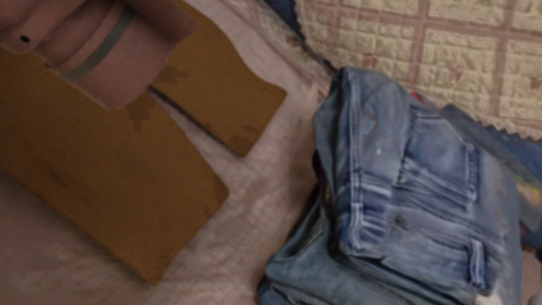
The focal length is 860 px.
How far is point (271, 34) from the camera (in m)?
1.262
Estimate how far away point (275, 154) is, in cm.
113.7
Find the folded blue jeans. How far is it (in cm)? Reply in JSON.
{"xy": [386, 206], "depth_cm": 92.8}
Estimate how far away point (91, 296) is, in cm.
94.3
